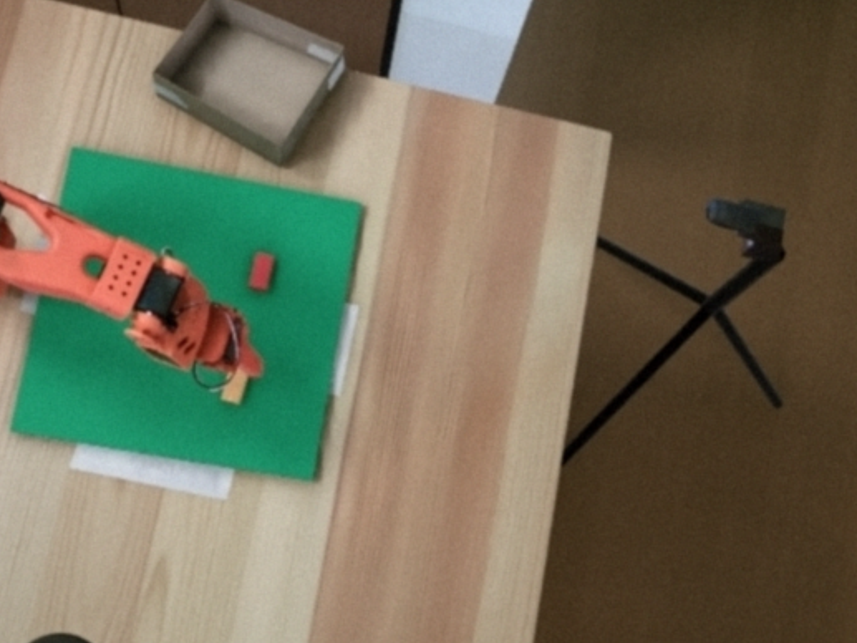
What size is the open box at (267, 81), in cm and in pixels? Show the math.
True size ≈ 13.1 cm
Edge pixels: (182, 32), (316, 110)
Apparent size = √((316 - 182)² + (110 - 32)²) = 155 px
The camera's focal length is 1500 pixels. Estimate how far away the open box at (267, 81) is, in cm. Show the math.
Depth = focal length · true size / apparent size = 1500 · 13.1 / 155 = 126.8 cm
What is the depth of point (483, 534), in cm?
132.1
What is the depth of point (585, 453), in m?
2.113
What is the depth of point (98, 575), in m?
1.256
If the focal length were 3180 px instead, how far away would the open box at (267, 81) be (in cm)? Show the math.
Depth = focal length · true size / apparent size = 3180 · 13.1 / 155 = 268.8 cm
